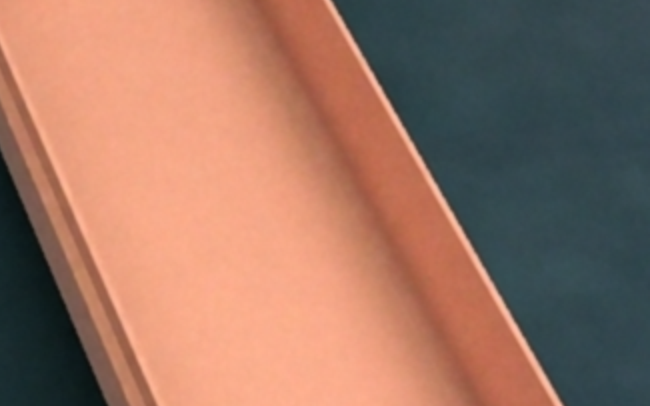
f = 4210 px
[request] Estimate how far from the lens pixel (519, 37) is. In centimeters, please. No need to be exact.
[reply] 61
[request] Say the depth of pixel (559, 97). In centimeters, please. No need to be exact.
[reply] 60
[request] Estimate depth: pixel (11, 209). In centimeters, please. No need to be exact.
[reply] 58
